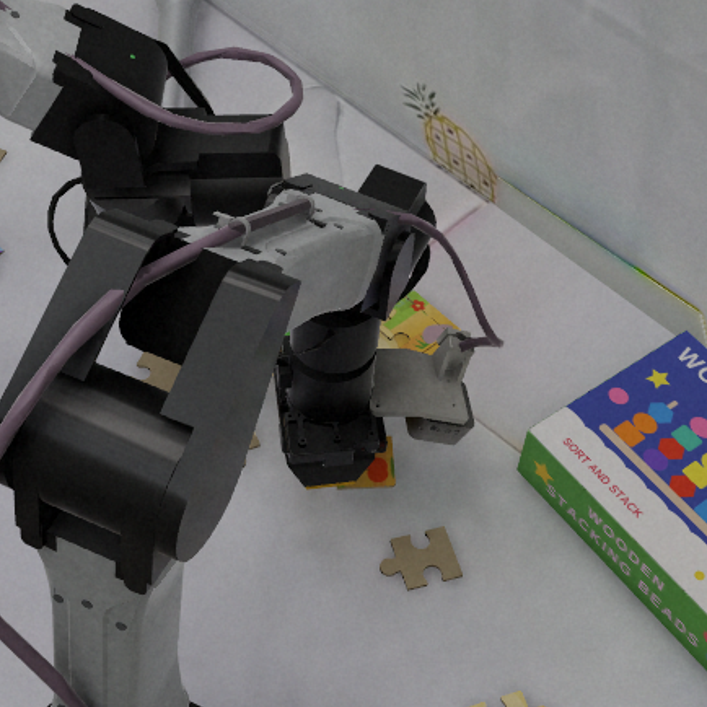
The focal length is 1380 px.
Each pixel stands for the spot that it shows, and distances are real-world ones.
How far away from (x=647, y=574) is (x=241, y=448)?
0.47 meters

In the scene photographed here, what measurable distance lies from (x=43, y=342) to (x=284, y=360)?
0.32 m

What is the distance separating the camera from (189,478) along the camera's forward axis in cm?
57.0

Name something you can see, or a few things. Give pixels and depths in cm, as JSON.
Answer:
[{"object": "silver tapered cylinder", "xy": [173, 4], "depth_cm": 134.6}]

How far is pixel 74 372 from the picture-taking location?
1.920 ft

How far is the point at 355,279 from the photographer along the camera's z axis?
2.479 feet

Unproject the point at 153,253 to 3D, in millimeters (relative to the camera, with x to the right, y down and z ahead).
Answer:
(-86, -44, 609)

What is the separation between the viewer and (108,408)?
1.916 feet

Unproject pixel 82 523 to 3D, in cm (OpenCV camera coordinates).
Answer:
(-11.6, 7.2, 62.4)

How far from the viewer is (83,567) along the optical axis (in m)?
0.63

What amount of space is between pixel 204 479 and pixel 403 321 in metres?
0.60

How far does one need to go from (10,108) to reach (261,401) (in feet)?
0.97

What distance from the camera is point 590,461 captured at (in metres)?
1.02

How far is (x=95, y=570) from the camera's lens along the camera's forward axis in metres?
0.62

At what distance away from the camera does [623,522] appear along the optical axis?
3.260ft
